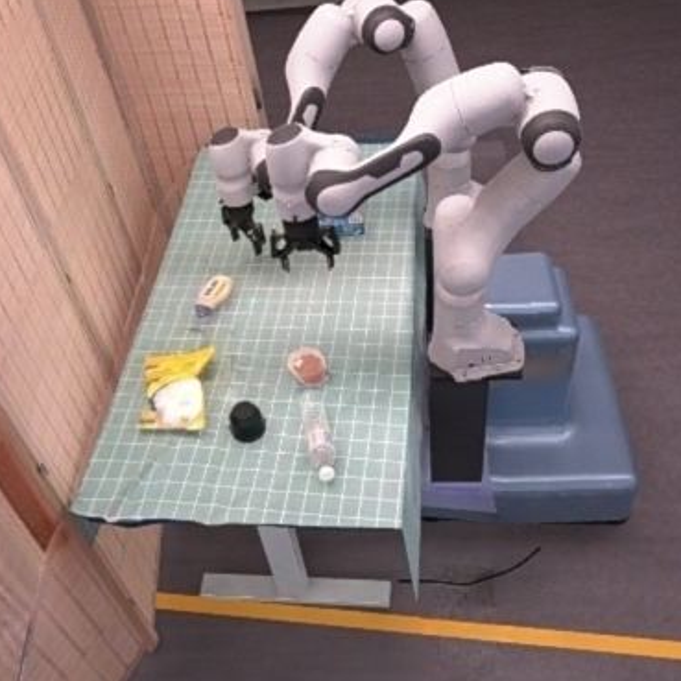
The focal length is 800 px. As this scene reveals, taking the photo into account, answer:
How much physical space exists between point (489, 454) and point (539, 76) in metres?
1.146

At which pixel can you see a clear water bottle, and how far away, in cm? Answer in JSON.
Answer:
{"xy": [322, 436], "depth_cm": 169.9}

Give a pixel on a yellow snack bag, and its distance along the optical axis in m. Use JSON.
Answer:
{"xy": [168, 401], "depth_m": 1.828}

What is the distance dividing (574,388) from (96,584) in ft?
4.718

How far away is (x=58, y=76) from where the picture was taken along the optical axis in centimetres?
197.0

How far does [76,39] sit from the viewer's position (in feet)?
7.288

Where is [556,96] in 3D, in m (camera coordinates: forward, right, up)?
(1.371, 0.371, 0.418)

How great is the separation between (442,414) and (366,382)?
23.2 centimetres

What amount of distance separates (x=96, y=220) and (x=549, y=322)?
4.029 feet

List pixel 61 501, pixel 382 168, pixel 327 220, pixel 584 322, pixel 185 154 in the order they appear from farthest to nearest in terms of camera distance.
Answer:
pixel 185 154, pixel 584 322, pixel 327 220, pixel 61 501, pixel 382 168

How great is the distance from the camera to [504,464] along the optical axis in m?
2.220

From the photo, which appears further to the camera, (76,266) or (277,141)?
(76,266)

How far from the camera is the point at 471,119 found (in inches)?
54.28

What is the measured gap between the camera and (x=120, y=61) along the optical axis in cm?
250.3

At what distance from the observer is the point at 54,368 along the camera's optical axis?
5.819 feet

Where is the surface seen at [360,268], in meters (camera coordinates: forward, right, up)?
(2.138, 0.055, 0.193)

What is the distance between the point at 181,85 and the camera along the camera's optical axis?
8.347ft

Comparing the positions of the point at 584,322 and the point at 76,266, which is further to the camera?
the point at 584,322

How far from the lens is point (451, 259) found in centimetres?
156.4
